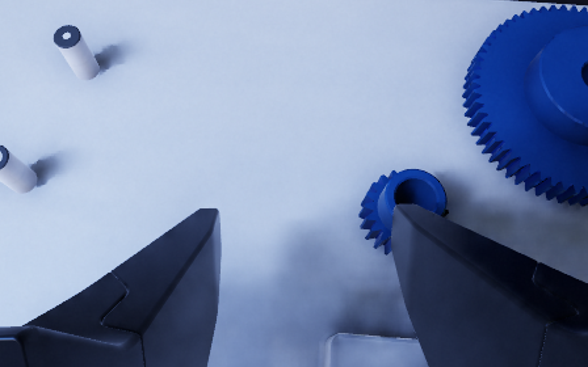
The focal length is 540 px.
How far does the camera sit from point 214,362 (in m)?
0.141

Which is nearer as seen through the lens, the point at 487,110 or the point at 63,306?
the point at 63,306

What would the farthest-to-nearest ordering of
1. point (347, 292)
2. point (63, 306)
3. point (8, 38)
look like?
1. point (8, 38)
2. point (347, 292)
3. point (63, 306)

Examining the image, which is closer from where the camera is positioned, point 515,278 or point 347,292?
point 515,278

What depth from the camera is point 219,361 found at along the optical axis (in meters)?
0.141

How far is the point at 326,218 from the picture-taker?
154 millimetres

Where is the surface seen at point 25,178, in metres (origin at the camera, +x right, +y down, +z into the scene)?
(-0.075, -0.001, 0.147)

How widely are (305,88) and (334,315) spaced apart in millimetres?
68

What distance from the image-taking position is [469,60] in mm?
173

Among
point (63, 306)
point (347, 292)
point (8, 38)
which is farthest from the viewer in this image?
point (8, 38)

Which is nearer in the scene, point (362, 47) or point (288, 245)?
point (288, 245)

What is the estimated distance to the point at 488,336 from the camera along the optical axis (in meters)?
0.075

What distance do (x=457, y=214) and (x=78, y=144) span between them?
0.113 meters

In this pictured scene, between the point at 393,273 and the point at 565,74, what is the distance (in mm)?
72

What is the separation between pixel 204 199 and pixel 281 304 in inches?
1.44

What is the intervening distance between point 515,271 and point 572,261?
0.091 meters

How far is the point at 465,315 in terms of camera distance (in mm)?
81

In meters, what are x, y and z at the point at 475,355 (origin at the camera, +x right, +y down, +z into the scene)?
(0.026, 0.024, 0.079)

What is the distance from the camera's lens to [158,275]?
7.5cm

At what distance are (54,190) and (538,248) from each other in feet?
0.453

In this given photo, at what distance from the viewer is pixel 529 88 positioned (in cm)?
15.6

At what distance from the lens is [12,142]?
15.7 cm

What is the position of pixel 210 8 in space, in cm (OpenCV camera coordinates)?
(-2.8, -5.8, 17.5)
